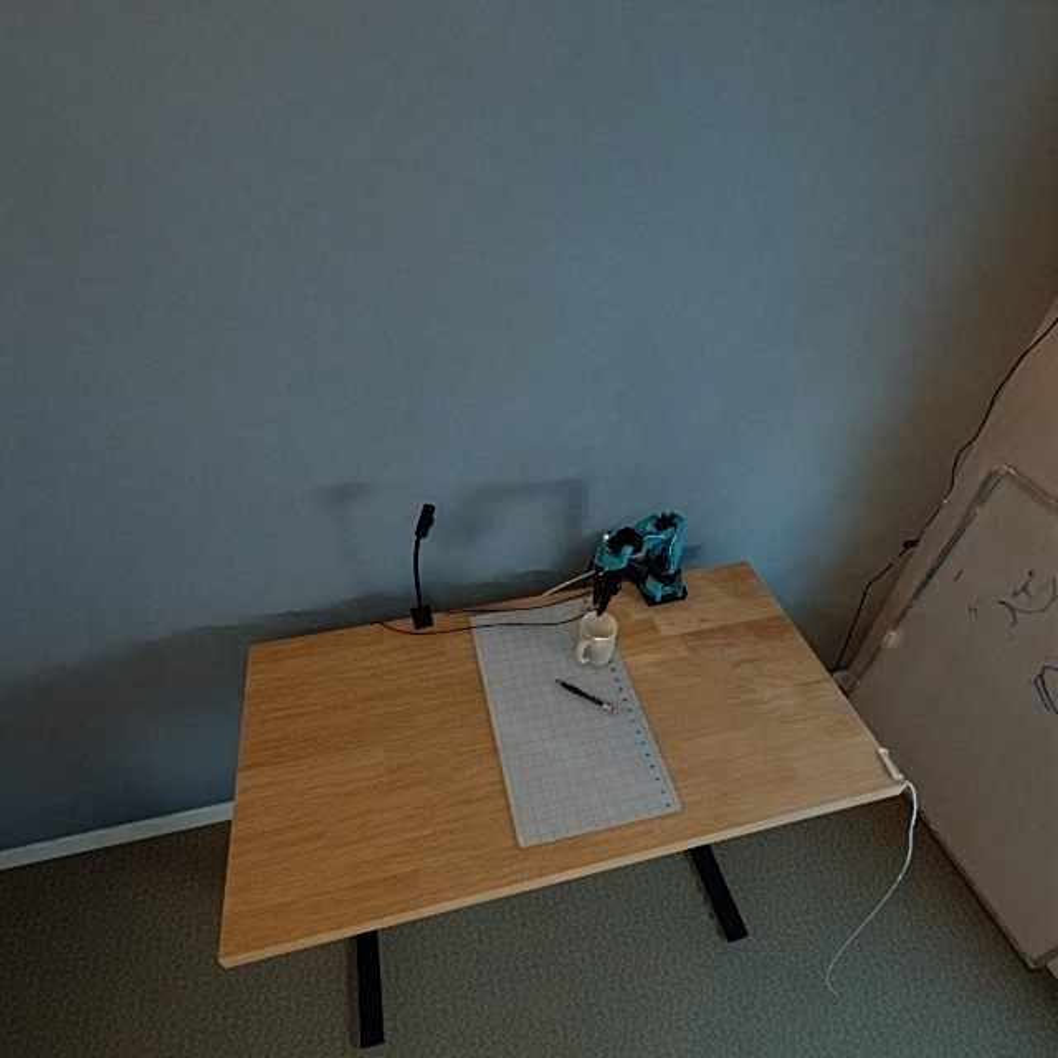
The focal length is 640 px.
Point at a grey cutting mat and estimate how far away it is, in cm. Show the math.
Position in the image: (577, 749)
Endpoints: (494, 732), (637, 701)
Span in pixels = √((637 − 494)² + (732 − 701)²) = 146 px
Physical span ≈ 30.3 cm
Depth = focal length × physical span / span in pixels = 640 × 30.3 / 146 = 132.8 cm
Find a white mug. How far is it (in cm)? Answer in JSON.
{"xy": [595, 627], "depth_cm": 141.7}
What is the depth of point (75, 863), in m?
1.92
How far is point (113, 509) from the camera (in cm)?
126.1
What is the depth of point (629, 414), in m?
1.42
